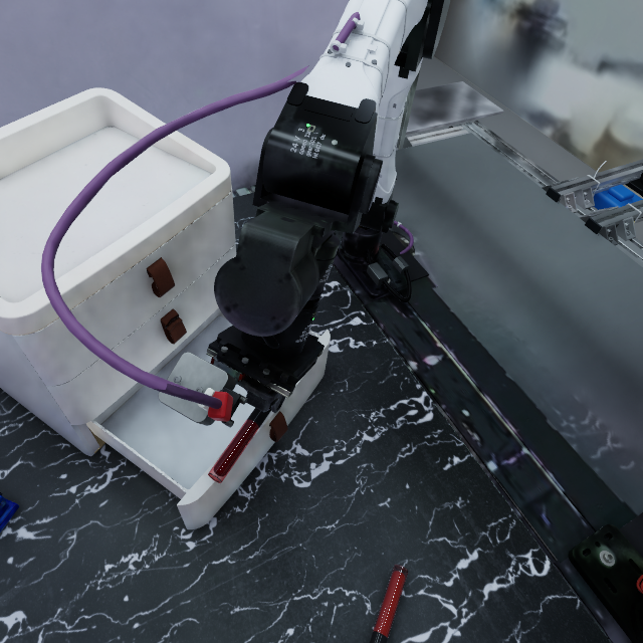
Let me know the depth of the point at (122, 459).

56.9 centimeters

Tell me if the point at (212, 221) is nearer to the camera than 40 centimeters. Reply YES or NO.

NO

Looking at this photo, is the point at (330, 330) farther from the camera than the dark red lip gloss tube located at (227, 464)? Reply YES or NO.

YES

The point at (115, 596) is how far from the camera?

48.1 centimeters

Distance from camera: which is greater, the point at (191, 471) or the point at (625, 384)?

the point at (625, 384)

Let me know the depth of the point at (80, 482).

54.8 centimeters

